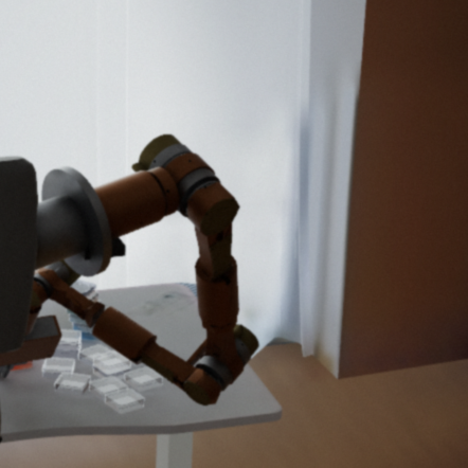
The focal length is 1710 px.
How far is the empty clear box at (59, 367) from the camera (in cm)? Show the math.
True size ≈ 5.8 cm
Opposite edges: (42, 367), (73, 367)
Size in the image = 73 - 42 = 31 px
Distance = focal length × true size / size in the image = 1710 × 5.8 / 31 = 319.9 cm
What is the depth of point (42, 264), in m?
2.453
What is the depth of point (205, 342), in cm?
289.1
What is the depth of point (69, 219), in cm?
245.8
